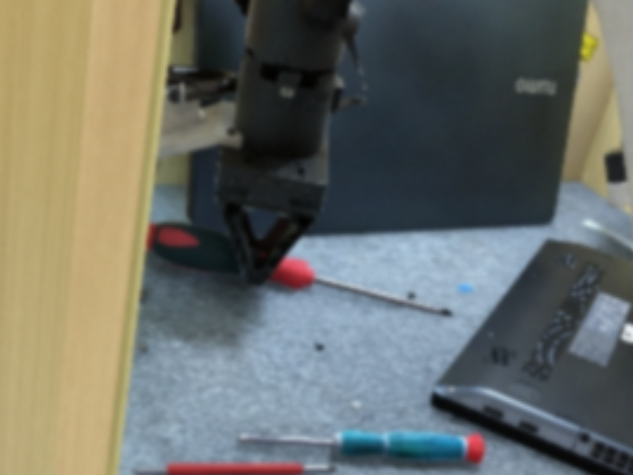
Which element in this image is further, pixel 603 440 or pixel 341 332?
pixel 341 332

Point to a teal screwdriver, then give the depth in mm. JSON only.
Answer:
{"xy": [473, 450], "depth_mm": 514}

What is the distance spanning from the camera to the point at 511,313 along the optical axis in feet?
2.17

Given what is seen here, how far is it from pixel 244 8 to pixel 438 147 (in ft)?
0.78

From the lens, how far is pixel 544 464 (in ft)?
1.75

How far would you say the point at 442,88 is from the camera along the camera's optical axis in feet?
2.56

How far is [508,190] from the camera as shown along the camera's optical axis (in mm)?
841

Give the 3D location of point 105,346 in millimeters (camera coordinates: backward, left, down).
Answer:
(-256, 55, 29)

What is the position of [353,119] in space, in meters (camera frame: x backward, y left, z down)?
(-0.743, -0.029, -0.086)

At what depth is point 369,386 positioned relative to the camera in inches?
22.50

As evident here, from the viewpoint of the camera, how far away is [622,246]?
87.3cm

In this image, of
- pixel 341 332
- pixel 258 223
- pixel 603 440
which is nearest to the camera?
pixel 603 440

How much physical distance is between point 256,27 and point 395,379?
0.716ft

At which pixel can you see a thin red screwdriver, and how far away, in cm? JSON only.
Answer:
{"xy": [291, 466], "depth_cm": 47.7}

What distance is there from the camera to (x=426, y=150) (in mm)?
785

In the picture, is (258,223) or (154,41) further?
(258,223)

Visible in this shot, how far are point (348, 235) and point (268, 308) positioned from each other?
15.2 centimetres

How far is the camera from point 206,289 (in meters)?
0.64

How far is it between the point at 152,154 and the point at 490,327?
0.44 meters
